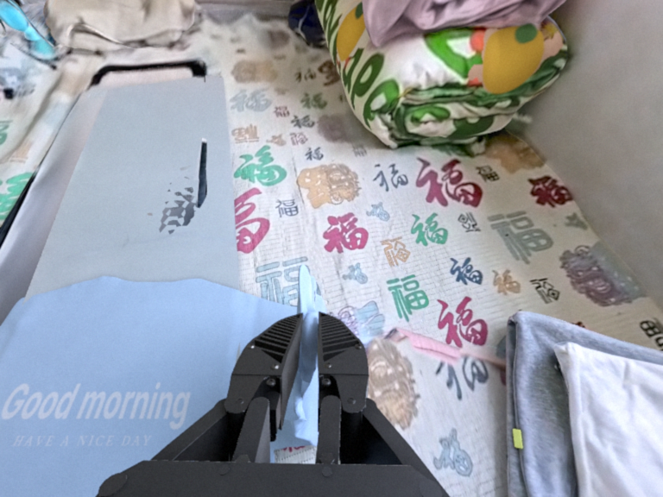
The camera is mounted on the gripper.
Could you tell me how far apart the grey folded garment at (512, 471) and the spot at pixel (202, 145) really are? Report lengths in inches. -> 38.6 in.
distance from the grey board at (119, 188) to the spot at pixel (25, 291)? Report lengths in inches. -> 11.2 in.
Hey, which is nearer the camera, the grey board at (119, 188) or the grey folded garment at (512, 471)? -> The grey folded garment.
Measure how far the spot at pixel (486, 3) and the spot at pixel (215, 106) are from each other. Report lengths in inches. -> 31.3 in.
Would you say the spot at pixel (202, 145) is behind the spot at pixel (197, 426), depth-wise, from the camera's view? True or false? -> True.
If I'm looking through this camera, how far away is the spot at pixel (215, 106)? Report lengths in inches. -> 34.0 in.
At what distance from the camera does the spot at pixel (231, 398) appear? Report lengths in inches. -> 4.0 in.
As seen in the photo, which lies farther from the camera: the spot at pixel (486, 3) or the spot at pixel (25, 291)? -> The spot at pixel (486, 3).
